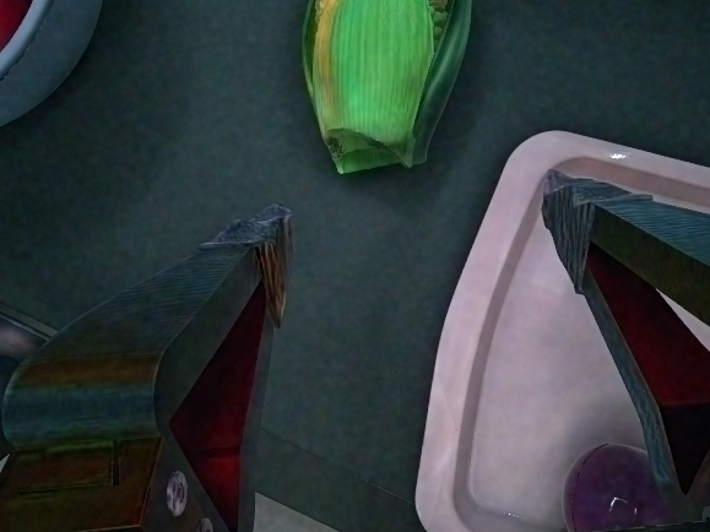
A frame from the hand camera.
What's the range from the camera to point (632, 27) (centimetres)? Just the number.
19.9

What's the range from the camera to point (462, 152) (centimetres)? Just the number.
20.6

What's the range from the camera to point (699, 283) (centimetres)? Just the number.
8.3

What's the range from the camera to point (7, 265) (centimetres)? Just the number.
21.5

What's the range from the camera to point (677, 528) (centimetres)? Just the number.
6.3

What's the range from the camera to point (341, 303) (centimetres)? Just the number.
21.3

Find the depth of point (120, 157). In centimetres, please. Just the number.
21.0

